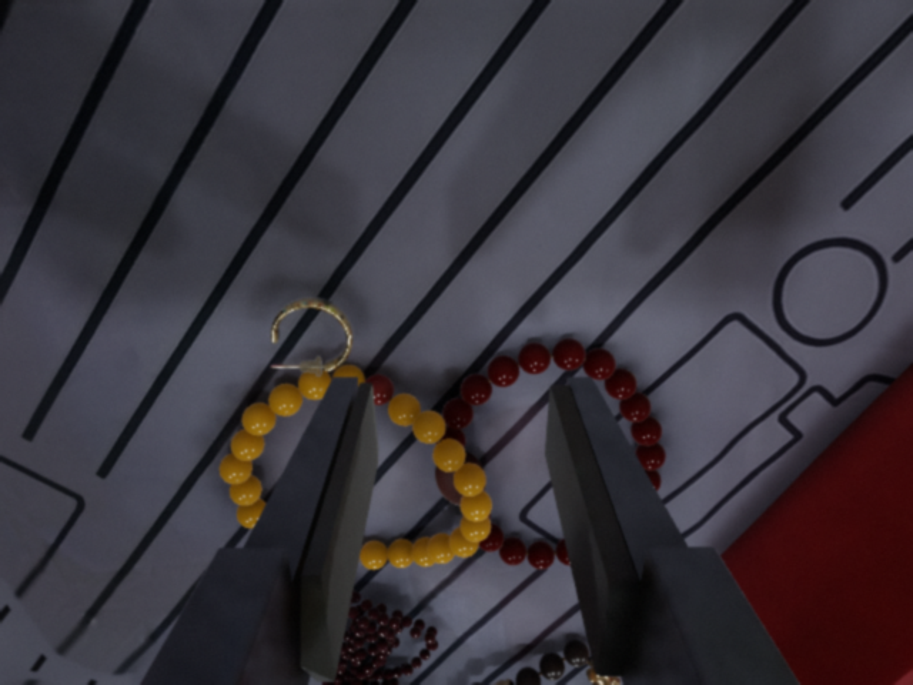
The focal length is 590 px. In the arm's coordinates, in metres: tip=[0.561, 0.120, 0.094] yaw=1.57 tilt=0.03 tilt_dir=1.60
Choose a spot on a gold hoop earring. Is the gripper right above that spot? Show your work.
Gold hoop earring: at (303, 301)
Spot straight below the gripper: (455, 326)
Gap right in the picture ≈ -0.032 m
Gap up in the picture ≈ 0.009 m
Picture right, in the arm's axes = (cos(yaw), sin(yaw)) = (cos(1.57), sin(1.57)) = (0.001, 1.000)
Picture up, in the arm's axes = (-sin(yaw), cos(yaw)) = (-1.000, 0.001)
Move = gap right * picture right + gap up * picture up = -0.032 * (0.001, 1.000) + 0.009 * (-1.000, 0.001) = (-0.009, -0.032) m
Target = tip + move = (0.561, 0.120) + (-0.009, -0.032) = (0.552, 0.088) m
Length of the move = sqrt((-0.009)^2 + (-0.032)^2) = 0.033 m
Lined up (within 0.02 m)? 0.033 >= 0.02, so no
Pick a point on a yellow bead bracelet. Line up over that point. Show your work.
Yellow bead bracelet: at (474, 494)
Spot straight below the gripper: (455, 326)
Gap right in the picture ≈ 0.004 m
Gap up in the picture ≈ -0.034 m
Picture right, in the arm's axes = (cos(yaw), sin(yaw)) = (cos(1.57), sin(1.57)) = (0.001, 1.000)
Picture up, in the arm's axes = (-sin(yaw), cos(yaw)) = (-1.000, 0.001)
Move = gap right * picture right + gap up * picture up = 0.004 * (0.001, 1.000) + (-0.034) * (-1.000, 0.001) = (0.034, 0.004) m
Target = tip + move = (0.561, 0.120) + (0.034, 0.004) = (0.595, 0.124) m
Length of the move = sqrt(0.034^2 + 0.004^2) = 0.034 m
Lined up to begin with (within 0.02 m)? 0.034 >= 0.02, so no
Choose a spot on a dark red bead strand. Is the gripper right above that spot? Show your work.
Dark red bead strand: at (363, 624)
Spot straight below the gripper: (455, 326)
Gap right in the picture ≈ -0.025 m
Gap up in the picture ≈ -0.083 m
Picture right, in the arm's axes = (cos(yaw), sin(yaw)) = (cos(1.57), sin(1.57)) = (0.001, 1.000)
Picture up, in the arm's axes = (-sin(yaw), cos(yaw)) = (-1.000, 0.001)
Move = gap right * picture right + gap up * picture up = -0.025 * (0.001, 1.000) + (-0.083) * (-1.000, 0.001) = (0.083, -0.025) m
Target = tip + move = (0.561, 0.120) + (0.083, -0.025) = (0.644, 0.095) m
Length of the move = sqrt(0.083^2 + (-0.025)^2) = 0.087 m
Lined up (within 0.02 m)? 0.087 >= 0.02, so no
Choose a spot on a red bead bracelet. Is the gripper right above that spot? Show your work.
Red bead bracelet: at (471, 396)
Spot straight below the gripper: (455, 326)
Gap right in the picture ≈ 0.004 m
Gap up in the picture ≈ -0.015 m
Picture right, in the arm's axes = (cos(yaw), sin(yaw)) = (cos(1.57), sin(1.57)) = (0.001, 1.000)
Picture up, in the arm's axes = (-sin(yaw), cos(yaw)) = (-1.000, 0.001)
Move = gap right * picture right + gap up * picture up = 0.004 * (0.001, 1.000) + (-0.015) * (-1.000, 0.001) = (0.015, 0.004) m
Target = tip + move = (0.561, 0.120) + (0.015, 0.004) = (0.576, 0.124) m
Length of the move = sqrt(0.015^2 + 0.004^2) = 0.016 m
Lined up (within 0.02 m)? 0.016 < 0.02, so yes
